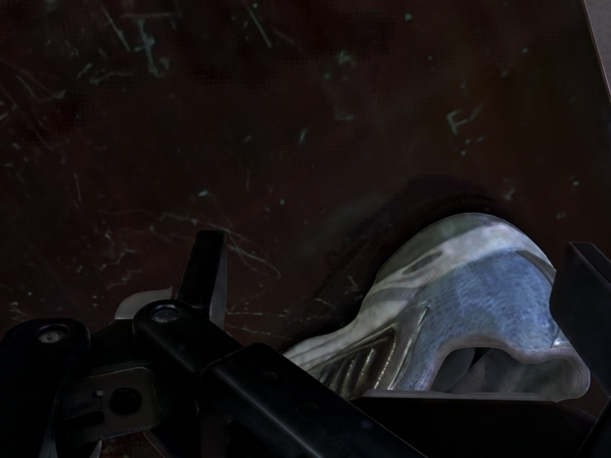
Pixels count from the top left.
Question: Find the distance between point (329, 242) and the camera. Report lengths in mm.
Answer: About 360 mm.

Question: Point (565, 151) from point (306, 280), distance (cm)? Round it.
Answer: About 16 cm.

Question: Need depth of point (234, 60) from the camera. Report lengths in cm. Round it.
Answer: About 31 cm.

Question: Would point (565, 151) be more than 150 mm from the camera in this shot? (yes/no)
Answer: Yes.

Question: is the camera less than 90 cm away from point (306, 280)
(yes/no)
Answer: Yes.

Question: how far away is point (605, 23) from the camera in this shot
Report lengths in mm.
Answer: About 1087 mm.

